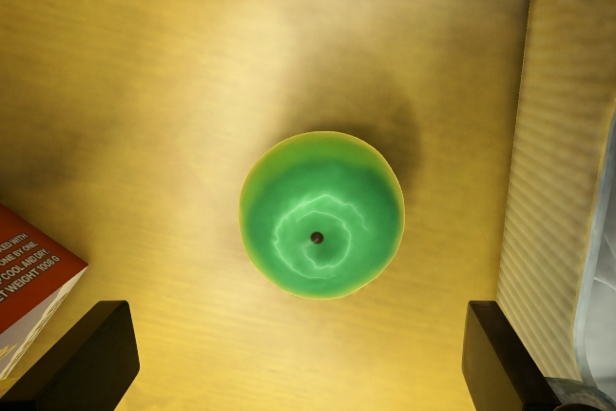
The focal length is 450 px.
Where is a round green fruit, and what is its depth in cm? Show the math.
Position in the image: (315, 233)
Edge pixels: (321, 131), (321, 299)
Span in the image = 299 − 131 = 168 px
Real span ≈ 7.3 cm
Distance from the camera = focal length × real span / span in the image = 450 × 7.3 / 168 = 19.6 cm
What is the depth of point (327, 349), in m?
0.279
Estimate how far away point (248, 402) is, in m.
0.292
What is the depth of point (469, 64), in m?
0.226
